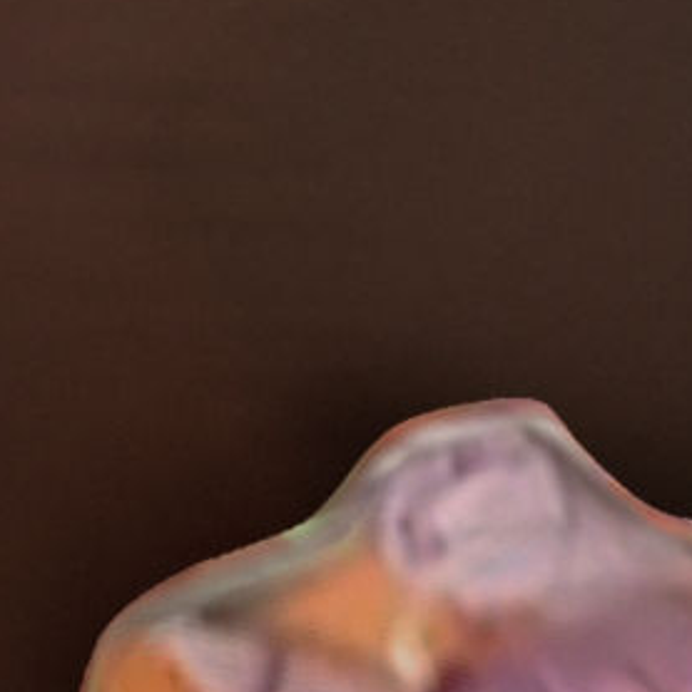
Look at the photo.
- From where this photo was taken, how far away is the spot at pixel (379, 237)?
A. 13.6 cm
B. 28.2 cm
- B
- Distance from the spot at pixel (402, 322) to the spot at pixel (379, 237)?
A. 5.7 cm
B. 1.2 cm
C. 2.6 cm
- C
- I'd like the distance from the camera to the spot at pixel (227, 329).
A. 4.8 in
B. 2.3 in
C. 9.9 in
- C
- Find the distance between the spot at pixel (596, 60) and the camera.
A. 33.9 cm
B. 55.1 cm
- A
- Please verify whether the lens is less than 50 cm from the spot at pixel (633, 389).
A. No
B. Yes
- B
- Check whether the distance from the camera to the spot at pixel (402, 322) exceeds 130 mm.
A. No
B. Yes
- B
